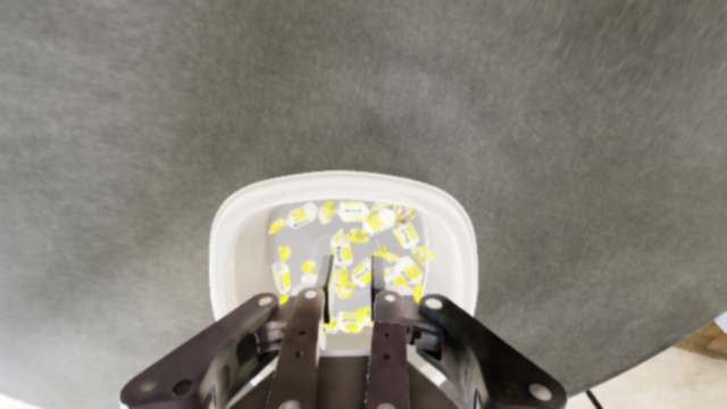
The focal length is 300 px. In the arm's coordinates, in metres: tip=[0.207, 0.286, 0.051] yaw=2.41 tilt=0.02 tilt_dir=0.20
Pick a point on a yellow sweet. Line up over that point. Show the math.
Yellow sweet: pixel (341, 242)
Going straight down, the gripper lands at: (356, 231)
Error right in the image ≈ -0.011 m
Error up in the image ≈ -0.010 m
Image right, in the arm's axes = (cos(yaw), sin(yaw)) = (cos(2.41), sin(2.41)) = (-0.744, 0.668)
Image up, in the arm's axes = (-sin(yaw), cos(yaw)) = (-0.668, -0.744)
Move = error right · image right + error up · image up = -0.011 · (-0.744, 0.668) + (-0.010) · (-0.668, -0.744) = (0.015, 0.000) m
Goal = tip + move = (0.207, 0.286) + (0.015, 0.000) = (0.222, 0.286) m
Length of the move = √(0.015² + 0.000²) = 0.015 m
Lined up before moving (within 0.02 m)? 0.015 < 0.02, so yes
